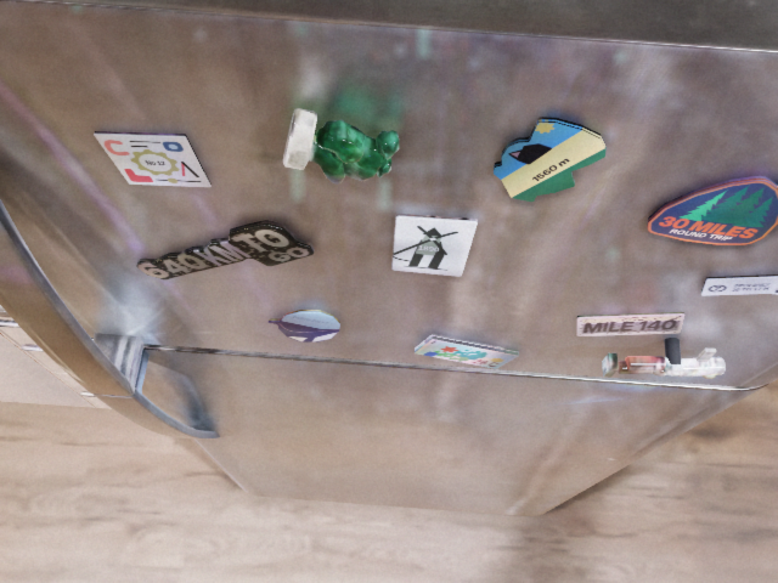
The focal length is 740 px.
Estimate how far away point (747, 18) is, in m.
0.34
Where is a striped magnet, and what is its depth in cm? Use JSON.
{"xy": [548, 148], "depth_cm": 40.4}
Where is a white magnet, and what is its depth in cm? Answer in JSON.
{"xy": [438, 244], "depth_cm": 51.7}
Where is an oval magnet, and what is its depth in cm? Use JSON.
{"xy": [319, 320], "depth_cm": 66.9}
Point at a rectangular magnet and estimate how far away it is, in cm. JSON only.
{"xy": [626, 323], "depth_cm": 62.9}
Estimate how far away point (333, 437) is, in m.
1.14
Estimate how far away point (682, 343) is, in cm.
66.8
